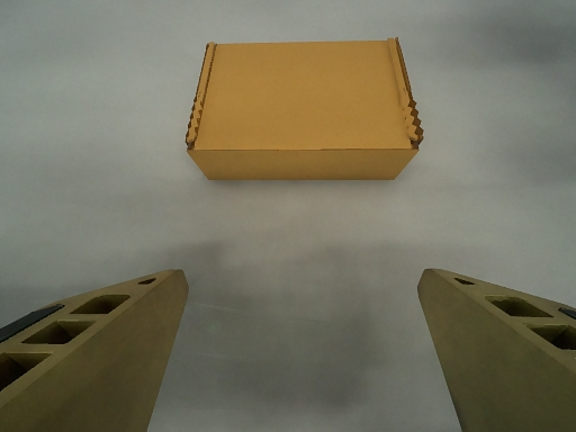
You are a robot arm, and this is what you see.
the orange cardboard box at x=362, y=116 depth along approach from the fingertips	9.7 cm
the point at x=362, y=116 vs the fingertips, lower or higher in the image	higher
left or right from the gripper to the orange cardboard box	right
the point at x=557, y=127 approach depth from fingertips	14.2 cm
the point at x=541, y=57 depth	22.4 cm
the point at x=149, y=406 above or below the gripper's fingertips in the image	below
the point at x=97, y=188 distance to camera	18.5 cm
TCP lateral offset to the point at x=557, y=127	right by 21.5 cm
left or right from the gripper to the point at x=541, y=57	right
